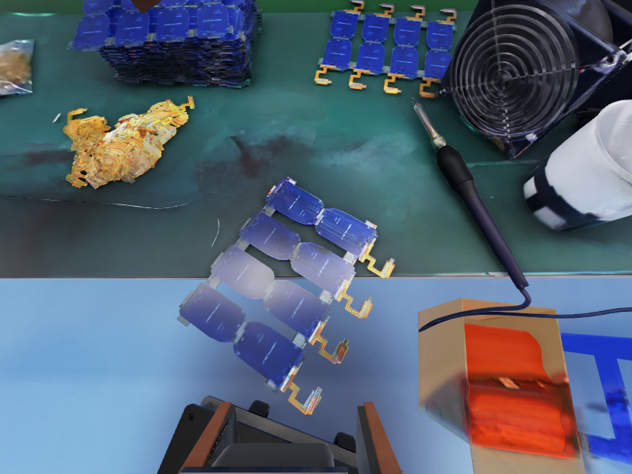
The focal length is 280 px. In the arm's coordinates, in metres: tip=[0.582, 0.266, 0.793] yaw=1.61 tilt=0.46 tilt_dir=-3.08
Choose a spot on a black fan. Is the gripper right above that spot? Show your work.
Black fan: pixel (575, 44)
Spot straight below the gripper: (316, 355)
Error right in the picture ≈ 0.203 m
Error up in the picture ≈ 0.246 m
Picture right, in the arm's axes = (cos(yaw), sin(yaw)) = (cos(1.61), sin(1.61)) = (-0.039, 0.999)
Picture up, in the arm's axes = (-sin(yaw), cos(yaw)) = (-0.999, -0.039)
Move = error right * picture right + error up * picture up = 0.203 * (-0.039, 0.999) + 0.246 * (-0.999, -0.039) = (-0.254, 0.193) m
Goal = tip + move = (0.582, 0.266) + (-0.254, 0.193) = (0.328, 0.459) m
Distance to move = sqrt((-0.254)^2 + 0.193^2) = 0.319 m
Lined up (within 0.02 m)? 0.319 >= 0.02, so no
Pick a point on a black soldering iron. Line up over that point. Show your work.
Black soldering iron: pixel (449, 160)
Spot straight below the gripper: (316, 355)
Error right in the picture ≈ 0.138 m
Error up in the picture ≈ 0.204 m
Picture right, in the arm's axes = (cos(yaw), sin(yaw)) = (cos(1.61), sin(1.61)) = (-0.039, 0.999)
Picture up, in the arm's axes = (-sin(yaw), cos(yaw)) = (-0.999, -0.039)
Move = error right * picture right + error up * picture up = 0.138 * (-0.039, 0.999) + 0.204 * (-0.999, -0.039) = (-0.209, 0.130) m
Goal = tip + move = (0.582, 0.266) + (-0.209, 0.130) = (0.373, 0.396) m
Distance to move = sqrt((-0.209)^2 + 0.130^2) = 0.246 m
Lined up before moving (within 0.02 m)? 0.246 >= 0.02, so no
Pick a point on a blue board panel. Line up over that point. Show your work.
Blue board panel: pixel (90, 38)
Spot straight below the gripper: (316, 355)
Error right in the picture ≈ -0.228 m
Error up in the picture ≈ 0.333 m
Picture right, in the arm's axes = (cos(yaw), sin(yaw)) = (cos(1.61), sin(1.61)) = (-0.039, 0.999)
Picture up, in the arm's axes = (-sin(yaw), cos(yaw)) = (-0.999, -0.039)
Move = error right * picture right + error up * picture up = -0.228 * (-0.039, 0.999) + 0.333 * (-0.999, -0.039) = (-0.324, -0.241) m
Goal = tip + move = (0.582, 0.266) + (-0.324, -0.241) = (0.258, 0.025) m
Distance to move = sqrt((-0.324)^2 + (-0.241)^2) = 0.404 m
Lined up before moving (within 0.02 m)? 0.404 >= 0.02, so no
